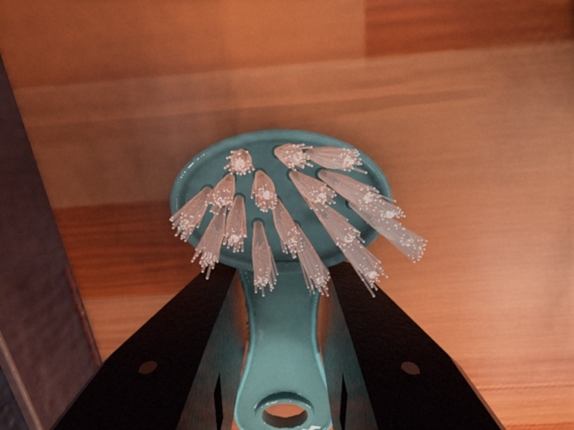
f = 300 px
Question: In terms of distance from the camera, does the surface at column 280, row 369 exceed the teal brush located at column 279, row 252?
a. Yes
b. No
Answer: a.

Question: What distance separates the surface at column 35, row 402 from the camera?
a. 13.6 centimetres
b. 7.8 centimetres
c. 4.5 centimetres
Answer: b.

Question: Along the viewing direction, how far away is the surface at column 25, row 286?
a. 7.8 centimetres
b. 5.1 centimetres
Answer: a.

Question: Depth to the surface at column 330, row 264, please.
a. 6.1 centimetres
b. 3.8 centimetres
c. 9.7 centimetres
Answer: a.

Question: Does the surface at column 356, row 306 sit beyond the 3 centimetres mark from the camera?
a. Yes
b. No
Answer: a.

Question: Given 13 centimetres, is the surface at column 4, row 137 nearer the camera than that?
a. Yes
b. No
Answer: a.

